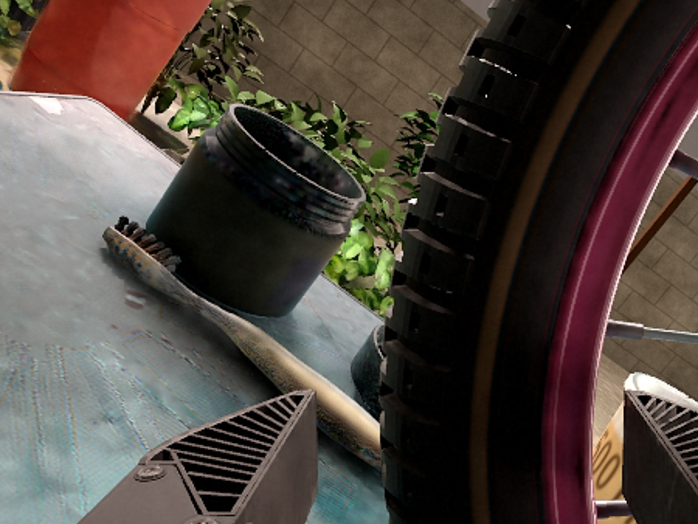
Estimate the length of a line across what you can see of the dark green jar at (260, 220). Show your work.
Actual size ≈ 8.5 cm
Opposite edges: (181, 167), (327, 264)
Size in pixels = √((327 - 181)² + (264 - 167)²) = 175 px
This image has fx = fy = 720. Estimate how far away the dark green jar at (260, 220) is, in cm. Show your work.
Distance = focal length · actual size / size in pixels = 720 · 8.5 / 175 = 35.0 cm
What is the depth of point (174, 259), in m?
0.34
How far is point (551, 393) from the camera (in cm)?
16.9
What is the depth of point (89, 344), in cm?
26.9
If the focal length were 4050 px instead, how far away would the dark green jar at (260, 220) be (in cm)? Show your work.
Distance = focal length · actual size / size in pixels = 4050 · 8.5 / 175 = 196.7 cm
